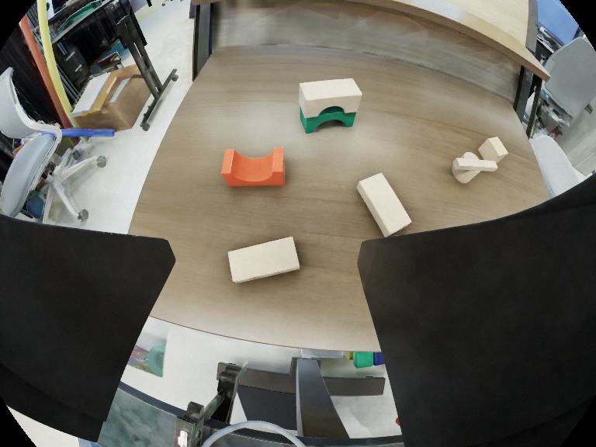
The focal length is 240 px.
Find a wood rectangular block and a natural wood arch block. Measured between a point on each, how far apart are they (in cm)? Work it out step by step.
Wood rectangular block: pixel (242, 266), depth ≈ 20.0 cm
Natural wood arch block: pixel (320, 100), depth ≈ 21.4 cm
Gap in the image plane ≈ 17.5 cm
Depth gap = 21.4 − 20.0 = 1.4 cm
Straight-line distance = √(gap in the image plane² + depth gap²) = √(17.5² + 1.4²) = 17.6 cm
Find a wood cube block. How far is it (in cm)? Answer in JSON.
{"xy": [494, 145], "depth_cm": 23.7}
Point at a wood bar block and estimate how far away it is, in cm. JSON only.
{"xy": [468, 165], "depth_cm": 21.0}
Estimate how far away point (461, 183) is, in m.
0.248
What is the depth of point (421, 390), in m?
0.036
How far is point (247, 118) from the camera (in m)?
0.277
